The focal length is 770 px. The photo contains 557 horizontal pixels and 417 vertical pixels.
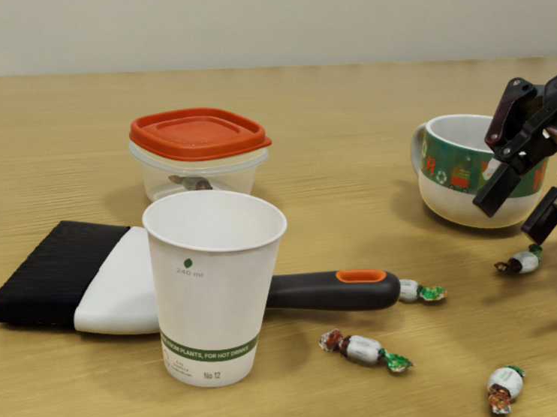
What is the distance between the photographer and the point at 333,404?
19.28 inches

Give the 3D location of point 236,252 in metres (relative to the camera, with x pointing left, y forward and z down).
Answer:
(0.025, 0.446, 0.026)

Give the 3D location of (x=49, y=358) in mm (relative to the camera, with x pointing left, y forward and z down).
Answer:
(154, 512, 101)

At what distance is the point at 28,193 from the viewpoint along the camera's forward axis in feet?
2.48

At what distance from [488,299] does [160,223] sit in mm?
288

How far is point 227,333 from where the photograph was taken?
0.48 m

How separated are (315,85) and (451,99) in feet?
0.69

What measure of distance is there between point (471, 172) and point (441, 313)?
0.16 meters

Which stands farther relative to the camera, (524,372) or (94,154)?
(94,154)

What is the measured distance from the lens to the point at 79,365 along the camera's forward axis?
50.7 centimetres

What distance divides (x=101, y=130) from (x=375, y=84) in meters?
0.49

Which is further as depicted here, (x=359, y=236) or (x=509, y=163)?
(x=359, y=236)

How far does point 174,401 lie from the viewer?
48.1cm

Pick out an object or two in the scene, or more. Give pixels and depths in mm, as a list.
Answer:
- white paper cup [217,343]: 478 mm
- white brush [104,270]: 567 mm
- sweet [499,395]: 493 mm
- red lid [207,131]: 723 mm

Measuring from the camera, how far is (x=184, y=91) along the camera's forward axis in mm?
1127

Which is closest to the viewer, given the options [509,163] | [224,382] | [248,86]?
[224,382]

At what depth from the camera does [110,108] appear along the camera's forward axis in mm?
1029

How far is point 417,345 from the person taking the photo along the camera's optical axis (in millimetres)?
559
